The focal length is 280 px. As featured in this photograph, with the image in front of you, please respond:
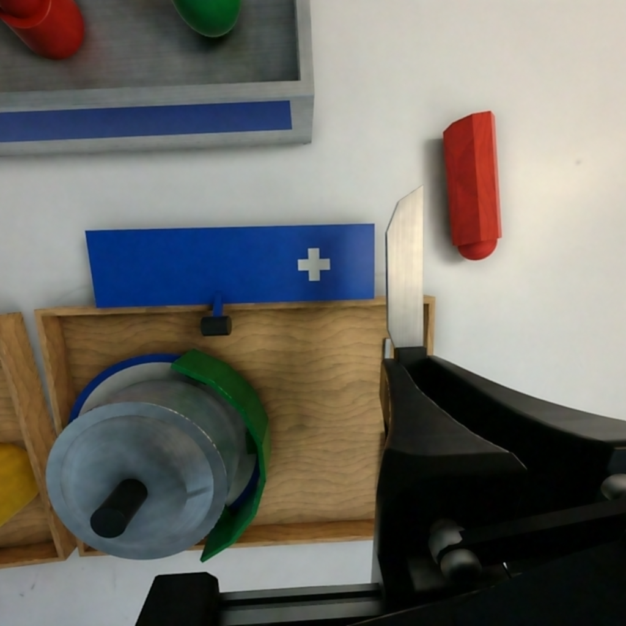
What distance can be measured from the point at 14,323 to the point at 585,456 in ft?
0.865

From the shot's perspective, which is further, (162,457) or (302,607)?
(162,457)

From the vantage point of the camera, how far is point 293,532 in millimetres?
194

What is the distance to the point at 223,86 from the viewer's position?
118 millimetres

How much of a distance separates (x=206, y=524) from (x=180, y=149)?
0.215 meters

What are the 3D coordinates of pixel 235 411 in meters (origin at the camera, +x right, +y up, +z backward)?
(-0.049, -0.062, -0.174)

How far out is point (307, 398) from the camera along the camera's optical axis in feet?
0.613

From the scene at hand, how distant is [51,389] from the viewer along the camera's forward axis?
167 mm

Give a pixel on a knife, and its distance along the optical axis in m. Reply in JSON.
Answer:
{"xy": [408, 344], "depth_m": 0.117}

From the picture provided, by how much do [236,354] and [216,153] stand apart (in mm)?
124

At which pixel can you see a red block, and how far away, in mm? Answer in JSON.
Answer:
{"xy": [464, 168], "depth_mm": 151}

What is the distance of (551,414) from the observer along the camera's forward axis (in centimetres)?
6.6

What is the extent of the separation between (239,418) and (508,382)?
186mm

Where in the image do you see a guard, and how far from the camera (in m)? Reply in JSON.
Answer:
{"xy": [233, 521], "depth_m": 0.177}

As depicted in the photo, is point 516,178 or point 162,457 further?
point 516,178

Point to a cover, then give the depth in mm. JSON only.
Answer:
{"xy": [174, 456], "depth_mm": 140}

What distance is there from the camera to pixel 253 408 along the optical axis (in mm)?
165

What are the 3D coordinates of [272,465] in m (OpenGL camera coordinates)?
(-0.029, -0.107, -0.194)

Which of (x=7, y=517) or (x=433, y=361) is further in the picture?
(x=7, y=517)

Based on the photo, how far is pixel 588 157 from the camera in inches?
6.79

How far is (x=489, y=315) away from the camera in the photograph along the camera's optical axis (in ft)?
0.610
